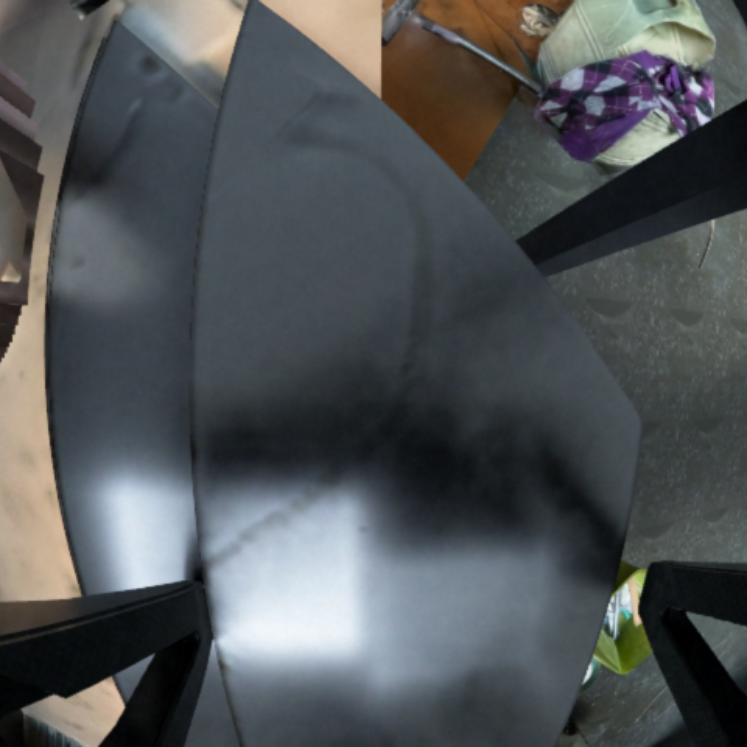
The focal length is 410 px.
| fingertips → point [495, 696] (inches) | 1.3 |
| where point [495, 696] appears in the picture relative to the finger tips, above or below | below |
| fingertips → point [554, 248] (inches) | 14.8 |
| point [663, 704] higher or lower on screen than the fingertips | lower |
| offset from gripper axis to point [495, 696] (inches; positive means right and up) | 0.6, -1.2 |
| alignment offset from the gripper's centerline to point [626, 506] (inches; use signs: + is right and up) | 1.7, 0.8 |
